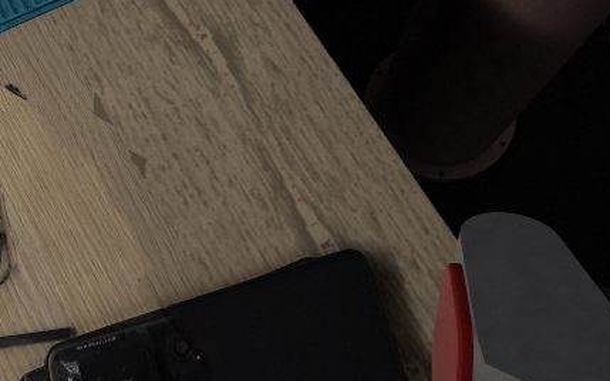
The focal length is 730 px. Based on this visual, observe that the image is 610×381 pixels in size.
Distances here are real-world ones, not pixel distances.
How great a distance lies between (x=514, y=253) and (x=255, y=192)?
243 mm

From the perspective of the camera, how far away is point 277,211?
1.230 ft

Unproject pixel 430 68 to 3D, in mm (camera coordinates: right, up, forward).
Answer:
(123, 121, 742)

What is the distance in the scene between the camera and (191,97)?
390 mm

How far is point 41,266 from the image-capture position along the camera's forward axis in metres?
0.355

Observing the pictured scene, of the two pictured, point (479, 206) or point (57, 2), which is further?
point (479, 206)

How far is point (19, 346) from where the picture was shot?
34.3 cm

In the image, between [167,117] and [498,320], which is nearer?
[498,320]

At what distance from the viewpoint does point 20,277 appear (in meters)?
0.353

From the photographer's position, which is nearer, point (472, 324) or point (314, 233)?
point (472, 324)

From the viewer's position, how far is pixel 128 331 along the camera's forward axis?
0.339 meters

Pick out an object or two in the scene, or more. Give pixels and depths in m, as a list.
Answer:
- thin black strip (6, 343): 0.341 m

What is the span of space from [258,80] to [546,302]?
0.935ft

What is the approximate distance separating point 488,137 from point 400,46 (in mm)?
145

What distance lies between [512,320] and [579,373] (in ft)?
0.044

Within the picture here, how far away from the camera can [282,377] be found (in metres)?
0.339

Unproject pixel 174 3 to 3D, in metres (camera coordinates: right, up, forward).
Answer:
(-0.074, 0.106, 0.407)

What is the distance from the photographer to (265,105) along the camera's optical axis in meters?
0.393
